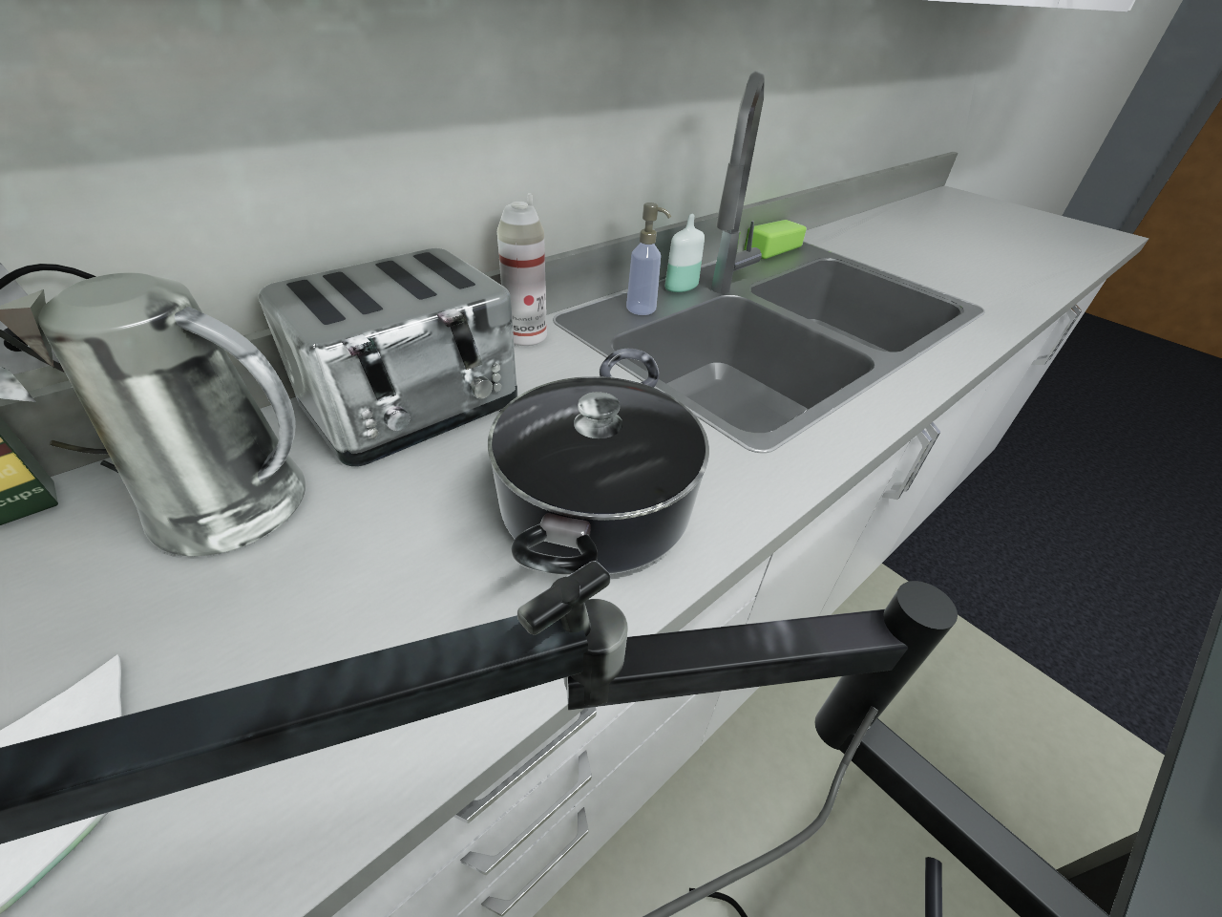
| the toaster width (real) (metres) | 0.308 |
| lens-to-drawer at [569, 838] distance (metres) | 0.899 |
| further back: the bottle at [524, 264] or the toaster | bottle |
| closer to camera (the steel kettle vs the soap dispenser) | steel kettle |
